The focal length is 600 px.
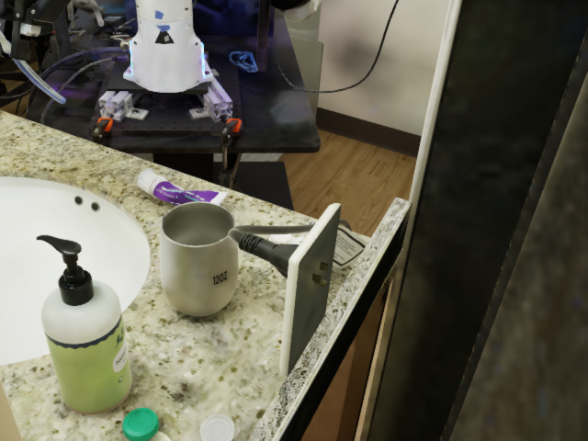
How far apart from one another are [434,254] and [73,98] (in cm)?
88.6

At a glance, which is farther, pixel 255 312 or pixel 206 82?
pixel 206 82

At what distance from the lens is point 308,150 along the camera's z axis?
1.219 metres

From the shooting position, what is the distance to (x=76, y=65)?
142.9 centimetres

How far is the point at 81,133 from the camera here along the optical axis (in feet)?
3.920

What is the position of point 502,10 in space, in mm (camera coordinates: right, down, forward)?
(210, -212, 609)

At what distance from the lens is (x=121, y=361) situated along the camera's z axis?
1.821ft

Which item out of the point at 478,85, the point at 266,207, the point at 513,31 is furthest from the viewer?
the point at 266,207

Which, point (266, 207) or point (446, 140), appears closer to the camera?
point (446, 140)

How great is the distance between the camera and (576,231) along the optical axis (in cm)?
50.7

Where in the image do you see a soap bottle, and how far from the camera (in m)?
[89,335], 0.505 m

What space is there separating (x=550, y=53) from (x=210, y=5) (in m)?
1.168

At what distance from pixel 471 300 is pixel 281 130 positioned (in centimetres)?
59.0

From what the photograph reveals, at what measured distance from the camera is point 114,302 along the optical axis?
1.725ft

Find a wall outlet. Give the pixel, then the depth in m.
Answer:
[309,303], 0.427 m

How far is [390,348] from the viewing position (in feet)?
3.108

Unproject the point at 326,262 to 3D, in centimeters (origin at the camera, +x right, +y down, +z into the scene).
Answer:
(2.4, 3.0, 43.6)

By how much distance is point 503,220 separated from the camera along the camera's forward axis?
2.416ft

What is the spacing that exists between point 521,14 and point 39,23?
0.489 metres

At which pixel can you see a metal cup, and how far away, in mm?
[197, 281], 629 mm
